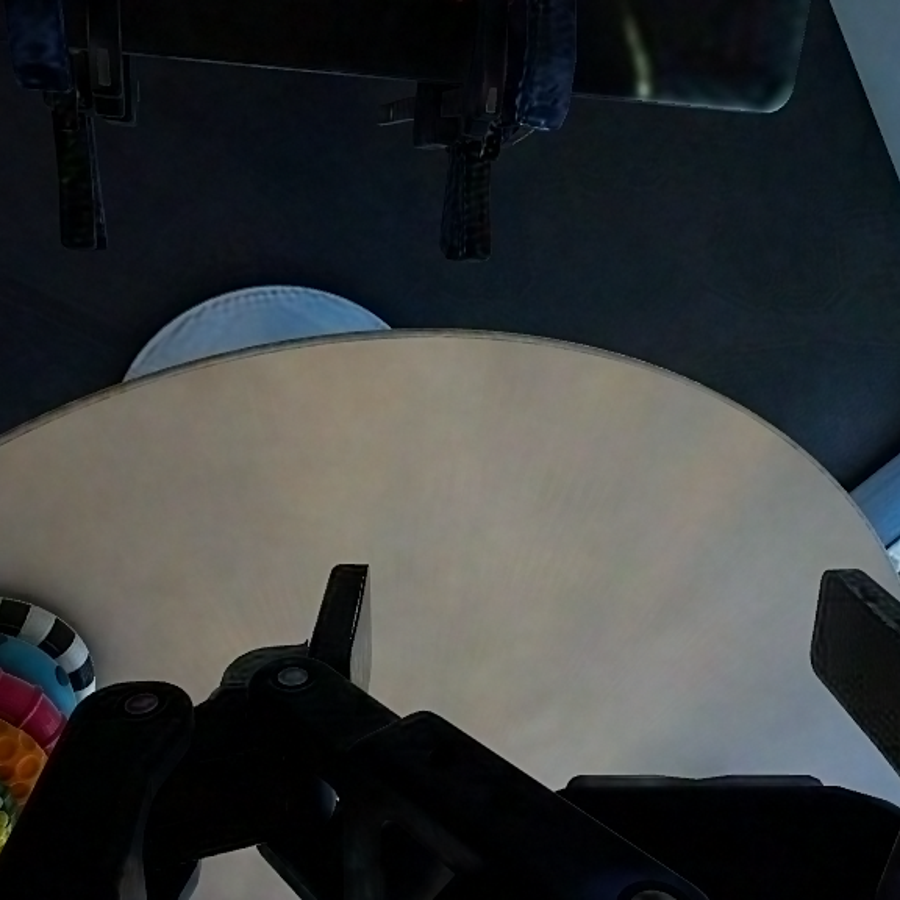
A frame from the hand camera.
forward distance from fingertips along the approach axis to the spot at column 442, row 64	33.1 cm
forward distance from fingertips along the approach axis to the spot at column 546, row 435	31.2 cm
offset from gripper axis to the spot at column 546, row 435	3.5 cm to the right; 5.5 cm down
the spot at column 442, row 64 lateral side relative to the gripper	Left
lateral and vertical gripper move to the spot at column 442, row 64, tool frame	2.4 cm to the left; 14.7 cm up
